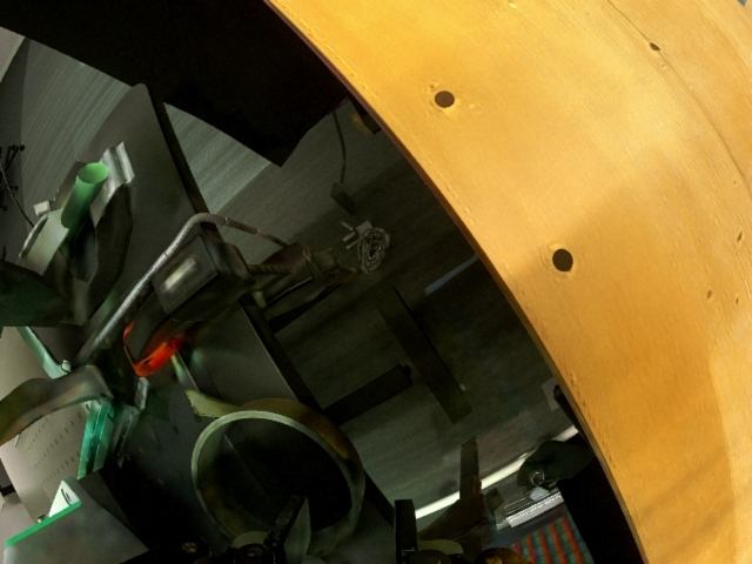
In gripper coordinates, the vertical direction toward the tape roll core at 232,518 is down.
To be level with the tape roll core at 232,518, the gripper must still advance 0.025 m.
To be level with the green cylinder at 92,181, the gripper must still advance 0.028 m.
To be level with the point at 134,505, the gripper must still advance 0.038 m.
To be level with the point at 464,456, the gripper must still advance 0.208 m.
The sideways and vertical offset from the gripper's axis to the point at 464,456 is 0.102 m right and 0.061 m down.
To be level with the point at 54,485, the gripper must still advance 0.136 m.
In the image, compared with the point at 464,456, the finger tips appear lower.
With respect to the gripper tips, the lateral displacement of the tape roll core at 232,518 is 0.066 m left.
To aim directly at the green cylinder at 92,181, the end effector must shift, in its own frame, up.
